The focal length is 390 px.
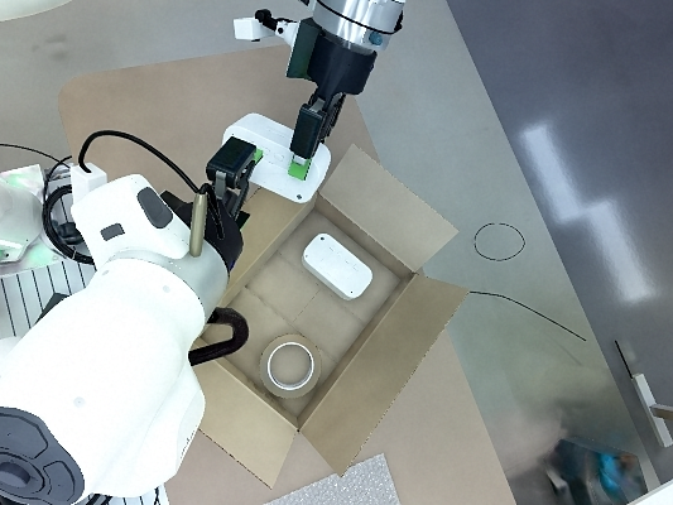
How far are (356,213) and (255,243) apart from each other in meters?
0.192

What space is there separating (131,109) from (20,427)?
78.0 centimetres

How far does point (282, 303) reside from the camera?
2.535 ft

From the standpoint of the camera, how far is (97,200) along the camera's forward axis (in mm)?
284

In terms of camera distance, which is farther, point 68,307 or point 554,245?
point 554,245

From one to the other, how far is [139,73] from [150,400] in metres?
0.815

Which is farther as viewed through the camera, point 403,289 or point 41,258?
point 41,258

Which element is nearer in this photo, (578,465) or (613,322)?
(578,465)

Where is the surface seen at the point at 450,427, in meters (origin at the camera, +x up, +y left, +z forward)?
(-0.351, -0.228, 0.775)

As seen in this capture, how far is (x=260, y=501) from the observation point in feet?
2.306

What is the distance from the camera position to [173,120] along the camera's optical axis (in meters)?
0.820

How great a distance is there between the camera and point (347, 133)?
0.871 m

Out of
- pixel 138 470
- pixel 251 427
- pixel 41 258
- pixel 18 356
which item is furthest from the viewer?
pixel 41 258

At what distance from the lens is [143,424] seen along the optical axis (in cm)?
23.8

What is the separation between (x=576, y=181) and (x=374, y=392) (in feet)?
6.255

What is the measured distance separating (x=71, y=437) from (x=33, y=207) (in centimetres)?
82.6

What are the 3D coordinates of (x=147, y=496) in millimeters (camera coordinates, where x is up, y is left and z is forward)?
(-498, 386, 796)

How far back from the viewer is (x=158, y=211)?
11.53 inches

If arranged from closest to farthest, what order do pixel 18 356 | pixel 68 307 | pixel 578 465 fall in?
1. pixel 18 356
2. pixel 68 307
3. pixel 578 465

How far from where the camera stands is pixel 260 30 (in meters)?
0.446

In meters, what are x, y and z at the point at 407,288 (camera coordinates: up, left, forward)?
(-0.066, -0.130, 0.709)

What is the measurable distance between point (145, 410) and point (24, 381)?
6.4cm

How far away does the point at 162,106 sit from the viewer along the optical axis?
0.822m
